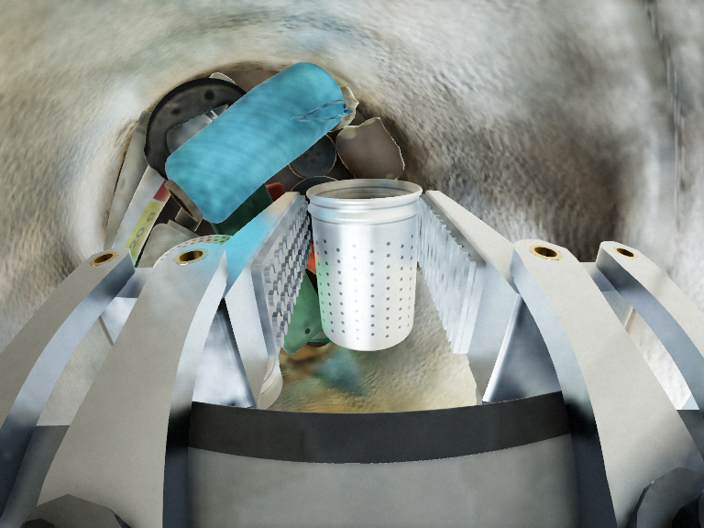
The light blue cylinder near x=261, y=133 and the brown china shard near x=360, y=152: which one is nearer to the camera? the light blue cylinder
What's the z-distance of the perforated metal cup near x=374, y=305 from the camera? Roughly is fine. 0.10 metres
Work out how far the surface at x=293, y=250 is from the camera's viewpoint. Roughly is fine. 0.08 metres
Give me the range from the camera to the surface at x=105, y=208. Roughly is fine. 0.09 metres
